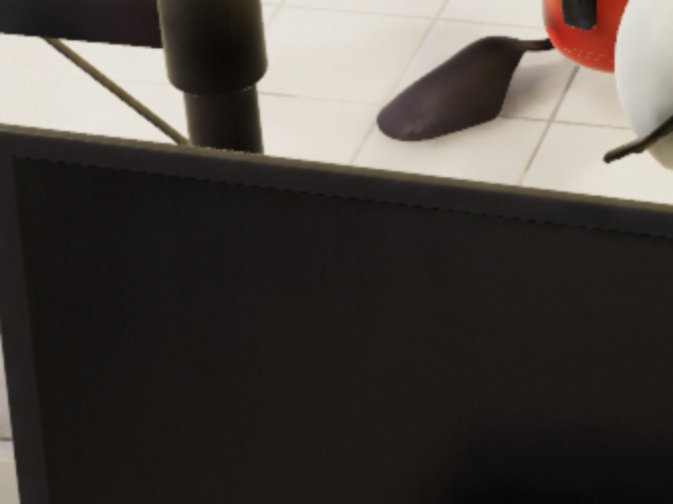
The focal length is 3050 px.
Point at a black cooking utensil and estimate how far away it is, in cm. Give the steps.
Position in the image: (454, 101)
Endpoints: (447, 60), (489, 120)
Span in pixels = sqrt((489 - 447)**2 + (120 - 60)**2) = 73 px
Physical span ~ 4.8 cm
Distance from the camera = focal length * physical span / span in pixels = 3050 * 4.8 / 73 = 200.5 cm
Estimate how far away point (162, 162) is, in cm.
103.0
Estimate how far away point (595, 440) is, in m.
1.035
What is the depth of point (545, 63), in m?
1.999
